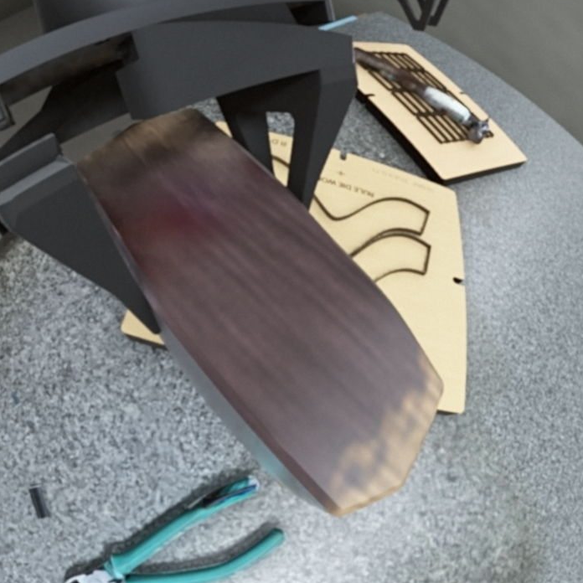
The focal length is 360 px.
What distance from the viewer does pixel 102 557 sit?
0.554ft

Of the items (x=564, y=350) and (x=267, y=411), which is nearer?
(x=267, y=411)

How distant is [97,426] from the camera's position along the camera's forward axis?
209 millimetres

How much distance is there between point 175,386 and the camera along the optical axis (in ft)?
0.766

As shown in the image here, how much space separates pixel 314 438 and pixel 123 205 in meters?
0.098

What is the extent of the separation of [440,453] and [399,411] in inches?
7.59

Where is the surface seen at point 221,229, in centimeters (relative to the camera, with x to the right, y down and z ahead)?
(-2.4, -2.1, 11.8)

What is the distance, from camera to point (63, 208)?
0.064 metres

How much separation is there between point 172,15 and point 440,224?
0.315 m

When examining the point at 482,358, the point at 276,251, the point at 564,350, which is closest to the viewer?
the point at 276,251

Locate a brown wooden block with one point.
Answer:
[291, 330]

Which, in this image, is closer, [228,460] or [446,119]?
[228,460]

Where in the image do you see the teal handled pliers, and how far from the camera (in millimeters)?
(96,579), 151 millimeters

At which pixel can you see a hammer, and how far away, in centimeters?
(404, 78), 41.6 centimeters

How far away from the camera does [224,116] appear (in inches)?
5.49

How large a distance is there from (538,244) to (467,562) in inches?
14.59

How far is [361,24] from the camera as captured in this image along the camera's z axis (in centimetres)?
58.0

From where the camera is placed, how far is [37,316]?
23.1cm

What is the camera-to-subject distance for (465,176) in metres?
0.378

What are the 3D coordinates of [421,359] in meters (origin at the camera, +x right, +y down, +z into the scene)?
(0.043, 0.022, 0.110)
